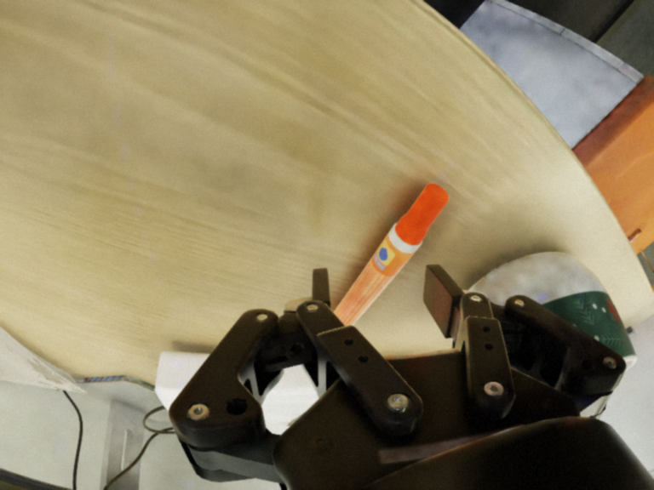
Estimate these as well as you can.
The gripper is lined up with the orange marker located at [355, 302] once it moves 0.3 inches left and 0.8 inches down.
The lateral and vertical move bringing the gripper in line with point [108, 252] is 6.1 inches left and 0.6 inches up.
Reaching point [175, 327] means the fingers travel 5.7 inches left, 2.7 inches down and 2.2 inches forward.
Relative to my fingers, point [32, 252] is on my left.
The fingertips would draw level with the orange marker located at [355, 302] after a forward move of 0.5 inches.
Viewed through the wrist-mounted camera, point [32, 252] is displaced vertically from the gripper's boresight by 0.6 inches up.
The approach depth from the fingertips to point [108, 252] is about 0.3 inches.
